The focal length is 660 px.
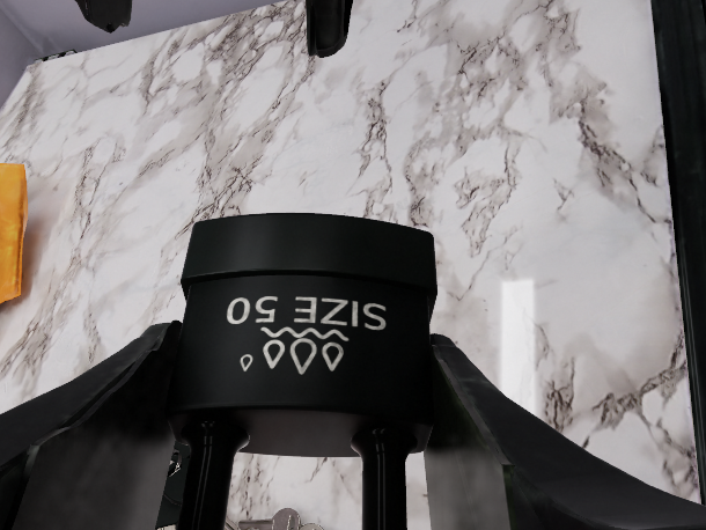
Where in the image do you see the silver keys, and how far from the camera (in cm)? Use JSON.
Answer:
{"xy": [280, 528], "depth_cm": 35.8}

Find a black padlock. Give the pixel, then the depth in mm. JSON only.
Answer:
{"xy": [271, 354], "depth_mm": 129}

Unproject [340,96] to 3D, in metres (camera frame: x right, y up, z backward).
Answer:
(-0.010, 0.142, -0.554)

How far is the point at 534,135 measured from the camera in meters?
0.451

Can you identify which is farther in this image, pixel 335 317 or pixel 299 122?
pixel 299 122

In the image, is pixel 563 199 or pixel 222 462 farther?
pixel 563 199

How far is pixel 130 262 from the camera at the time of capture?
21.16 inches

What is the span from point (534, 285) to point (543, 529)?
33.0cm

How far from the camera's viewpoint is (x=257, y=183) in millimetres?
532

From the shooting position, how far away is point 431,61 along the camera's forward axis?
0.535 metres

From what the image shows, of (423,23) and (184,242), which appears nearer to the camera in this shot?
(184,242)

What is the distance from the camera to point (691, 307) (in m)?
0.350

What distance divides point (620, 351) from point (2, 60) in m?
0.799

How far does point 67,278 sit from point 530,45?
421 mm

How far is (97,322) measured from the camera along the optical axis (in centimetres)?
51.2

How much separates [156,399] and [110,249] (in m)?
0.461

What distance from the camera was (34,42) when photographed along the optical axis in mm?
854

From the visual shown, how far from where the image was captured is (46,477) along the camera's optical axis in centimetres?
8.3

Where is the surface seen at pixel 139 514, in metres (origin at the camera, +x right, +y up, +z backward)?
(-0.039, -0.045, -0.119)
